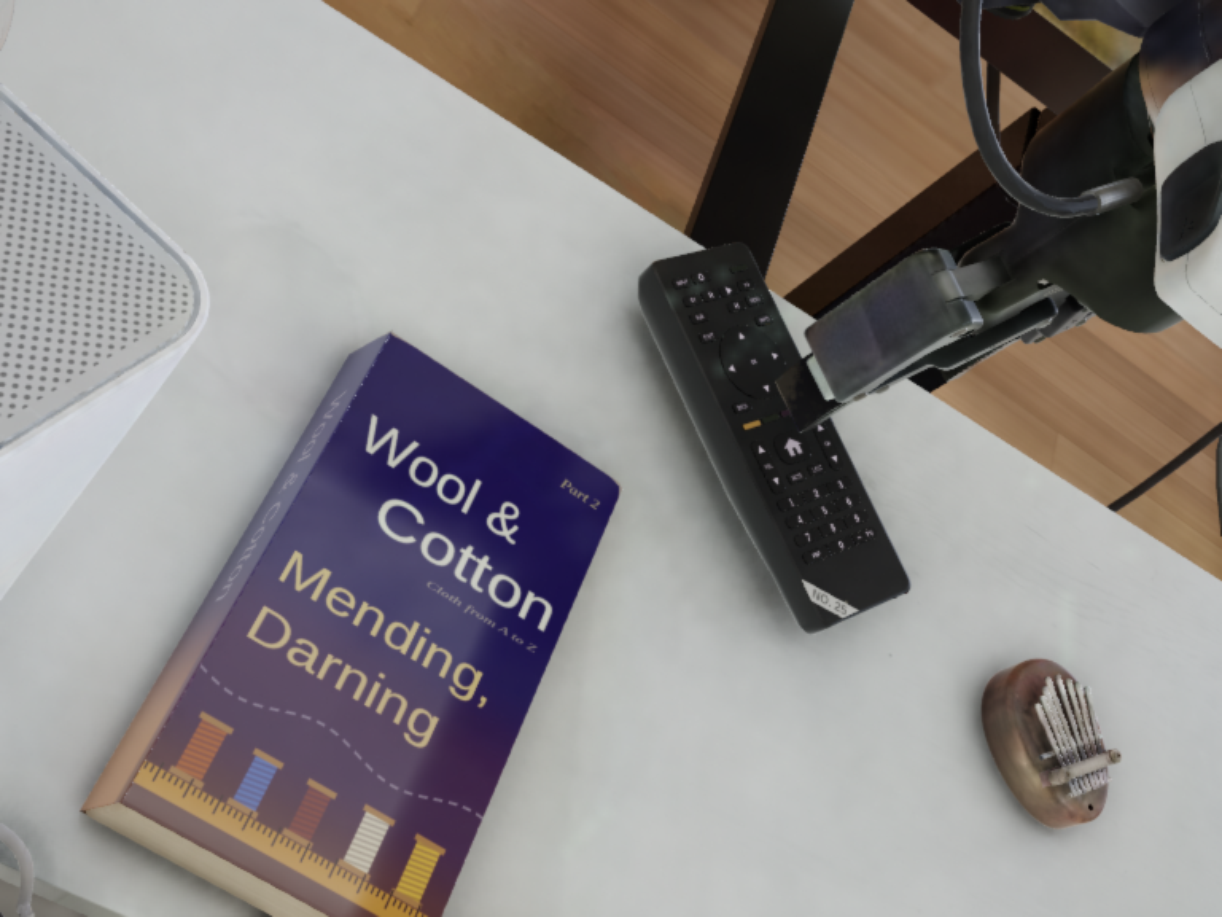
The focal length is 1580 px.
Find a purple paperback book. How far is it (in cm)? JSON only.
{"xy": [368, 663], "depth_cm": 50.7}
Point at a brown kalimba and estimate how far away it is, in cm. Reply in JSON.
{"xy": [1022, 715], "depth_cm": 66.1}
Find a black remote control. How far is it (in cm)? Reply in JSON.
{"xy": [821, 495], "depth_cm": 63.3}
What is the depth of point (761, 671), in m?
0.624
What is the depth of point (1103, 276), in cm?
47.2
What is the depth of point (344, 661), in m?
0.503
